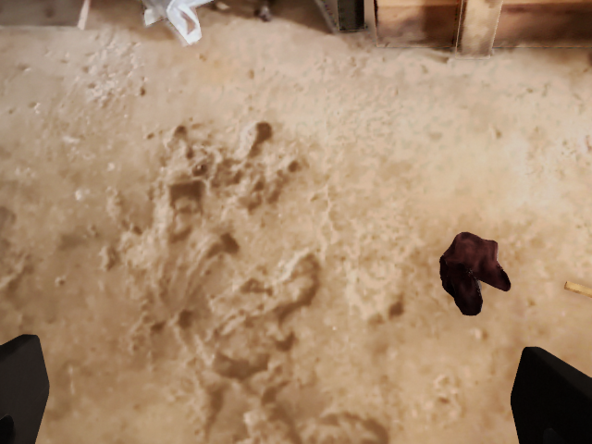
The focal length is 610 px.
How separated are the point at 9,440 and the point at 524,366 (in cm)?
9.1

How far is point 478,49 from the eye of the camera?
0.843 metres

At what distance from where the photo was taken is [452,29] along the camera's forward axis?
2.746 feet

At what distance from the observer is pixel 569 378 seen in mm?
97

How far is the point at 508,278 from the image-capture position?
2.402 ft

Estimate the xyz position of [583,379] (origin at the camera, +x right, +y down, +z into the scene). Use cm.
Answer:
(4.5, 2.5, 9.7)

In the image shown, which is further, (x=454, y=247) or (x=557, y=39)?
(x=557, y=39)

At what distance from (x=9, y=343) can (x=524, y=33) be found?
0.853 metres

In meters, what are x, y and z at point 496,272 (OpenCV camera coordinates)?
(0.241, 0.061, 0.736)

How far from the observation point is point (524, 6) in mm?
776

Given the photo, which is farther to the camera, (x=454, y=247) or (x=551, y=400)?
(x=454, y=247)

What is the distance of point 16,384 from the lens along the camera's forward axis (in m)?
0.104

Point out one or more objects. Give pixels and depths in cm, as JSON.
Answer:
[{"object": "dark red cloth rag", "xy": [466, 251], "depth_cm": 74.1}]

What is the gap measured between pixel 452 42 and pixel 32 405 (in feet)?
2.791

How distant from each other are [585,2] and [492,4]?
0.382 feet

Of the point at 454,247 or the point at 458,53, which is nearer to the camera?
the point at 454,247

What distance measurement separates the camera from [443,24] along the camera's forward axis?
32.67 inches

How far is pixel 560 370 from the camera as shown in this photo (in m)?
0.100
